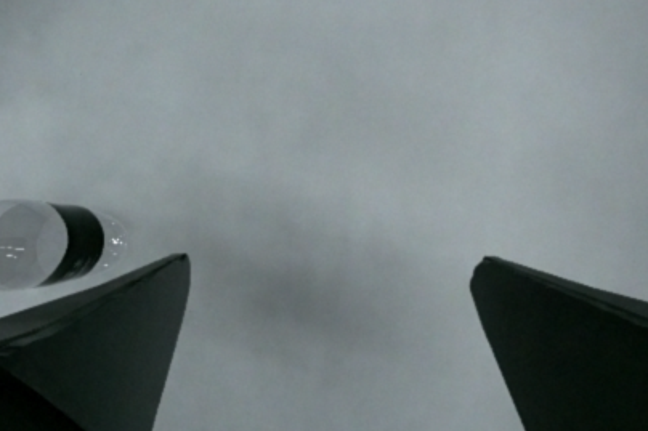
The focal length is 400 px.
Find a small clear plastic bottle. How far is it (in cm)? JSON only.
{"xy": [4, 260], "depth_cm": 23.1}
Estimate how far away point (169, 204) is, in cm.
35.4
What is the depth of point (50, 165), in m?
0.38
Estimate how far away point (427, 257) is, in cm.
31.7
